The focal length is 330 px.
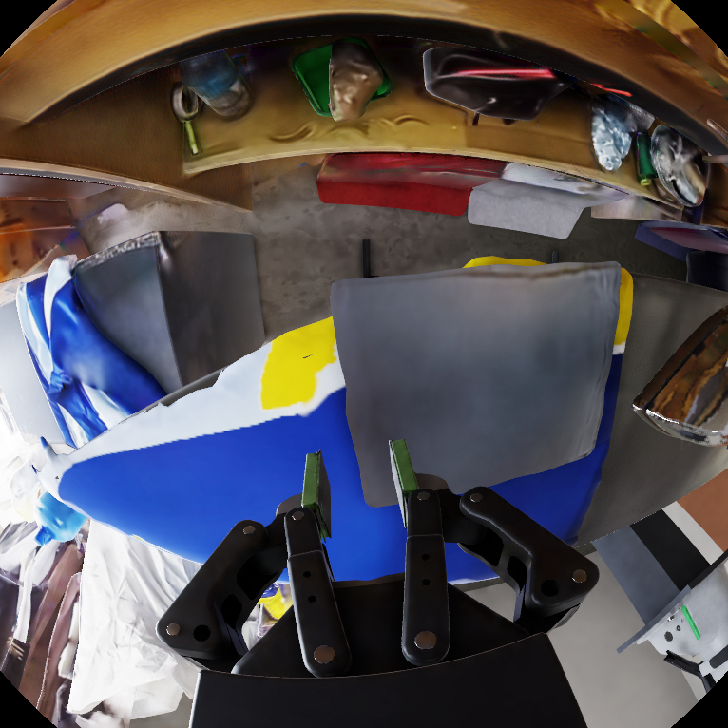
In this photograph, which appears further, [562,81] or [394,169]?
[394,169]

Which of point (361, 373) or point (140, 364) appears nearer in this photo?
point (361, 373)

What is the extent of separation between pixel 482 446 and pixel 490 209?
0.878m

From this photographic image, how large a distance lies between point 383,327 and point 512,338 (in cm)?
7.4

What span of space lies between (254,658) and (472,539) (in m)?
0.087

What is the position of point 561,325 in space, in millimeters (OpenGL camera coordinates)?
(118, 23, -170)

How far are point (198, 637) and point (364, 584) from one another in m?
0.055

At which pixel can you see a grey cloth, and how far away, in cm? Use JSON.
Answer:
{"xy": [499, 408], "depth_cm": 18.7}

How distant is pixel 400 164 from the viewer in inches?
23.45

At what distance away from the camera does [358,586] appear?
0.083 meters

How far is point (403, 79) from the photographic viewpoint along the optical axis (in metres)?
0.362

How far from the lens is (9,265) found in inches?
17.21

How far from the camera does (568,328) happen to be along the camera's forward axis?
0.172 m

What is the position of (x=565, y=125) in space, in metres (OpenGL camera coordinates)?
(0.353, 0.418, -0.392)

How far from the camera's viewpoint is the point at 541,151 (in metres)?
0.412

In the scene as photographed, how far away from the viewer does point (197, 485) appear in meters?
0.200

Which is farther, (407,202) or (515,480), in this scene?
(407,202)

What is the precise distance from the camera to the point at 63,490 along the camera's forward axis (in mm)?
200
